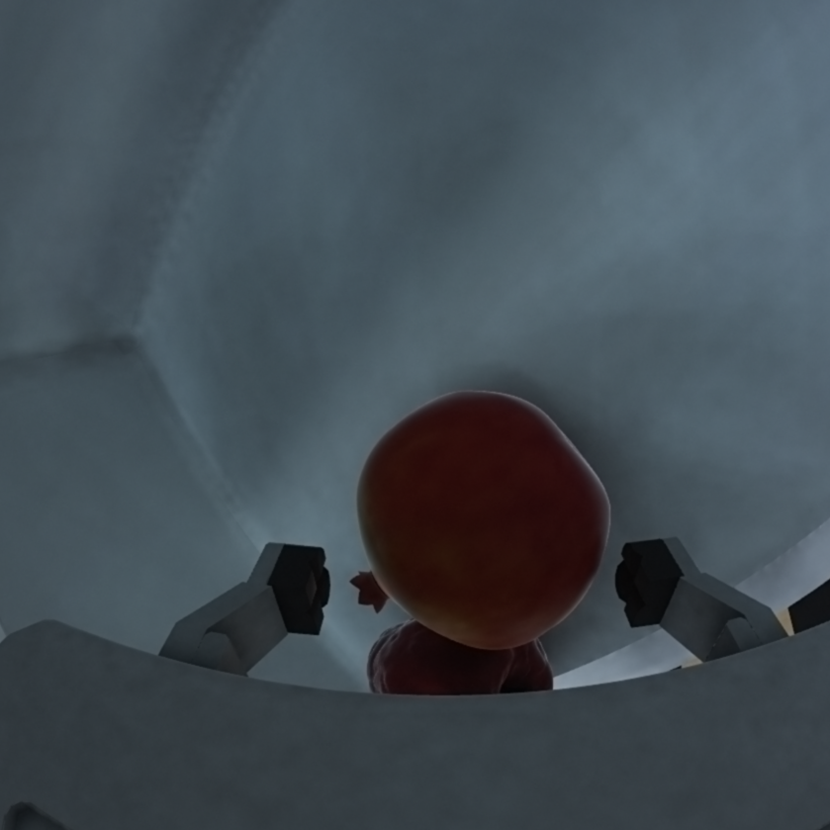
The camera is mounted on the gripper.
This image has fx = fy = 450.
[request] Tell me how to nudge the arm so it's aiming right at point (522, 432). Measure in m. A rough figure will do. Format: JSON Use signs: + is right and up.
[reply] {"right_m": 0.01, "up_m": 0.04}
[request] Tell me how to nudge the arm so it's aiming right at point (514, 654). Measure in m. A rough figure will do. Format: JSON Positive means right and up.
[reply] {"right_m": 0.02, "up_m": -0.06}
[request] Tell me how to nudge the arm so it's aiming right at point (536, 668). Measure in m. A rough figure will do. Format: JSON Use signs: + is right and up.
[reply] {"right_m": 0.03, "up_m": -0.07}
[request] How far must the jaws travel forward to reach the level of point (536, 668), in m? A rough figure will do. Format: JSON
[reply] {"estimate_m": 0.01}
